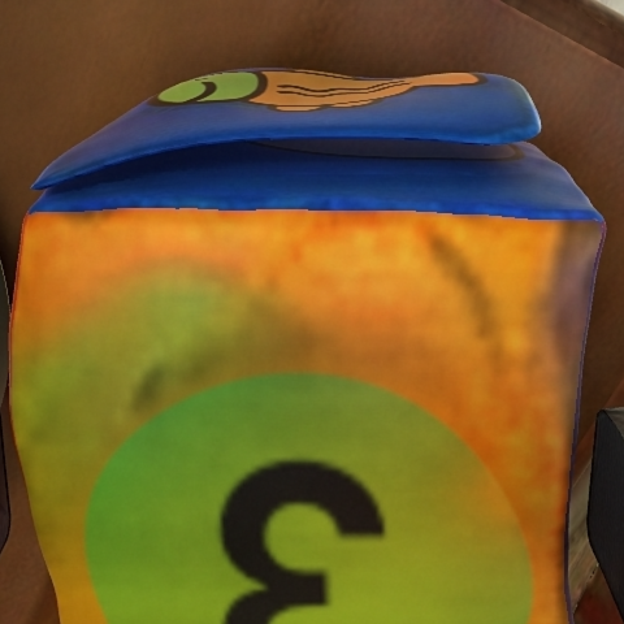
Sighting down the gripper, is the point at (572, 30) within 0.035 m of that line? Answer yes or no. No
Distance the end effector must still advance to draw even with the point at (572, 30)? 5.5 cm
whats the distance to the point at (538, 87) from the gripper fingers 8.3 cm
